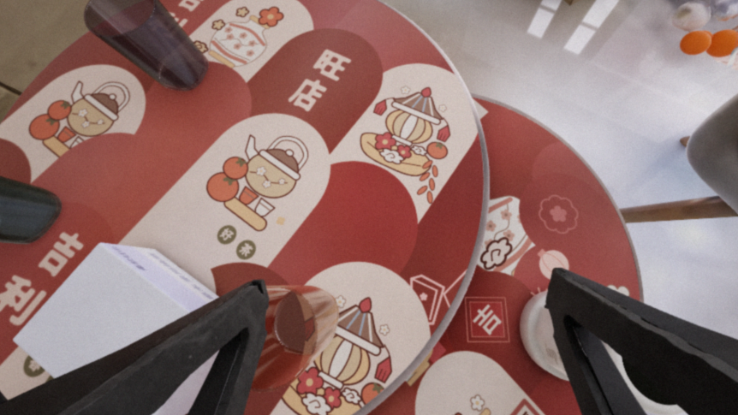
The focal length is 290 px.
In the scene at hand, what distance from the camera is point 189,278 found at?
0.316m

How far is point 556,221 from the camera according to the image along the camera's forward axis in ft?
1.154

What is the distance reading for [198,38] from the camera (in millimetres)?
402

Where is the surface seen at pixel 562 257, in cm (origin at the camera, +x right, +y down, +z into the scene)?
(24.2, 6.0, 34.1)

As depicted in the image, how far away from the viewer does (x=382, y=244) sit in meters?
0.312

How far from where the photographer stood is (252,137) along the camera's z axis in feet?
1.174

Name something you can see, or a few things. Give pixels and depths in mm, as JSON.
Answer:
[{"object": "dark purple cup", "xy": [175, 56], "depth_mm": 337}, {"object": "clear cup", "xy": [10, 209], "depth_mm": 316}]

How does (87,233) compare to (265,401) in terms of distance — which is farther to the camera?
(87,233)

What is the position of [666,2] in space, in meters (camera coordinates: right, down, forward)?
(0.922, -0.637, 0.773)

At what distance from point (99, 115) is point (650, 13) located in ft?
4.396

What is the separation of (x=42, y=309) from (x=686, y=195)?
113.3 centimetres

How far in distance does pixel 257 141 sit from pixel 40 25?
2.013ft

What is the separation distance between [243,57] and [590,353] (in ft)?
1.476

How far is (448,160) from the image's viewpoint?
32.5 centimetres

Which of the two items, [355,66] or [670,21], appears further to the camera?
[670,21]

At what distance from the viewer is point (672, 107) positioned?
70.1 cm

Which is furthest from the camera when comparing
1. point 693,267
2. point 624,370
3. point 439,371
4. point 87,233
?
point 693,267

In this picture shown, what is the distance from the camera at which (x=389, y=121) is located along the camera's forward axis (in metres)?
0.345
